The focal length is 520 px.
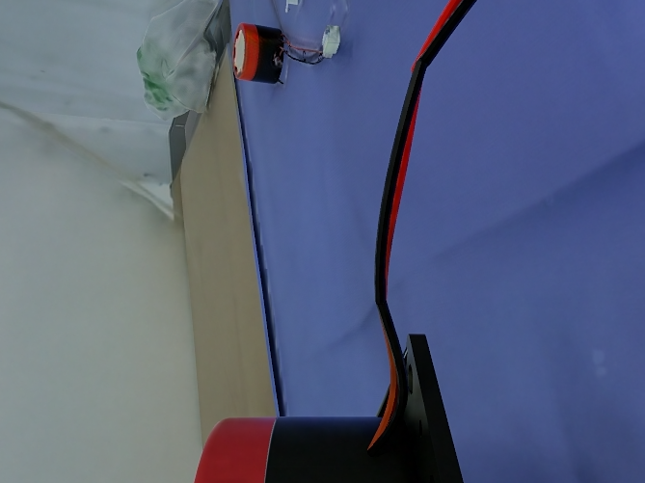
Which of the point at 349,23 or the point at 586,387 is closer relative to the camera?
the point at 586,387

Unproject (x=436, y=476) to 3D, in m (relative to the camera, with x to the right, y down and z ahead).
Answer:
(0.016, 0.033, 0.070)

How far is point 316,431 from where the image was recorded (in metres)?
0.096

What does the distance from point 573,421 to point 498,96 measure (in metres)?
0.152

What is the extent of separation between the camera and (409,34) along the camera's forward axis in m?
0.323

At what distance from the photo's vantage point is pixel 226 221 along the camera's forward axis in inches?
27.99

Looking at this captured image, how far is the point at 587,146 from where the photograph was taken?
8.18 inches

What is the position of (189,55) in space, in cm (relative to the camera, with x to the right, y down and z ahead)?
(-18.0, -25.1, 72.2)

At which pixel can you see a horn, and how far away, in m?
(262, 67), 0.516 m

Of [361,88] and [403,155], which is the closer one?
[403,155]

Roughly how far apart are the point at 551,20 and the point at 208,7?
589mm

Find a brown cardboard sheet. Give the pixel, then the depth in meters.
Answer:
(246, 350), 0.621 meters

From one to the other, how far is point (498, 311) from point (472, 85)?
0.117 m

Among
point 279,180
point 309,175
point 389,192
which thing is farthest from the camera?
point 279,180

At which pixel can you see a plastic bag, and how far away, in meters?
(167, 41), 0.717 meters

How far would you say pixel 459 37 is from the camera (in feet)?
0.921

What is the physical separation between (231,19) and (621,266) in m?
0.640

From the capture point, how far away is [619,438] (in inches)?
7.52

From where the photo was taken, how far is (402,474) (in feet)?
0.281

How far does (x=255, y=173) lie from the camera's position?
2.022ft
